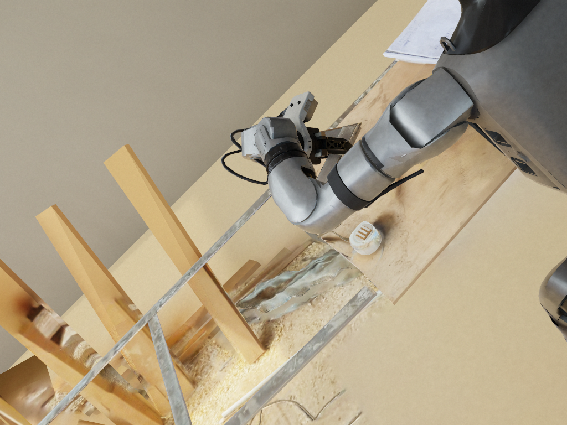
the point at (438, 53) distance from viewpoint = 105.7 centimetres
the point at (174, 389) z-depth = 99.4 centimetres
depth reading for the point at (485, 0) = 53.7 centimetres
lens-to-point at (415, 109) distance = 59.1 centimetres
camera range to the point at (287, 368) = 84.2 centimetres
